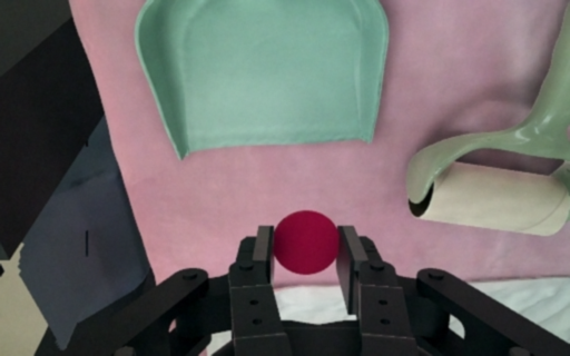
With respect to the gripper tips, the lateral displacement of the lint roller seen at x=550, y=131 is 149 millimeters to the right.
The side of the gripper that the cream cylindrical roll seen at x=522, y=204 is on is the right.
In the camera picture, the vertical way to aim at the lint roller seen at x=550, y=131 is up.
